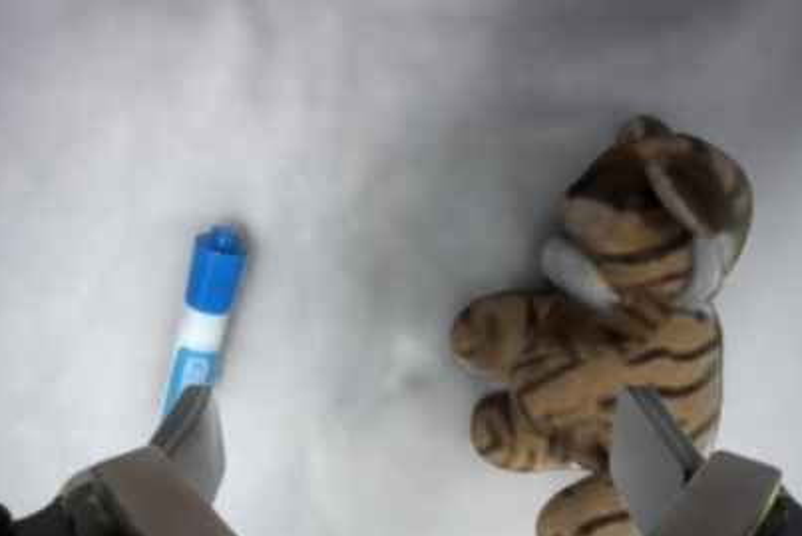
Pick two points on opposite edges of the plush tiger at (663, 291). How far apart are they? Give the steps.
Physical span ≈ 12.5 cm
Opposite edges: (512, 470), (750, 189)
Span in pixels = √((750 − 512)² + (470 − 189)²) = 368 px
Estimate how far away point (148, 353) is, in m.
0.284
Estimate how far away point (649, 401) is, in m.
0.147
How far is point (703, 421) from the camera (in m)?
0.231
